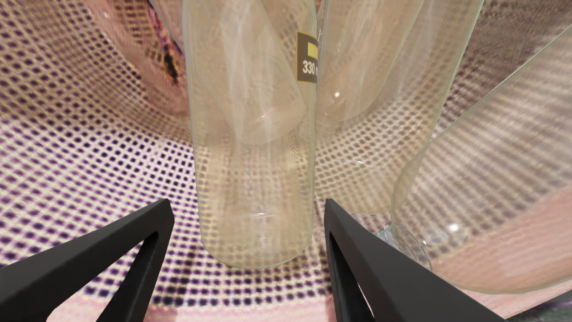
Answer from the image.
- From the camera, how far is pixel x=87, y=6?
- 17.9 centimetres.
- How far away from the viewer does pixel x=196, y=232 sit?
- 16.4 centimetres.
- pixel x=188, y=161 further from lens than the bottle at x=262, y=170
- Yep.
- Pixel x=362, y=288 is how far from the camera?
- 6.6 centimetres.
- Is pixel x=254, y=305 in front of pixel x=351, y=226, as seen from the camera?
- Nope.
- What depth would a depth sensor at the camera report for pixel x=72, y=90?
- 16.4 centimetres.
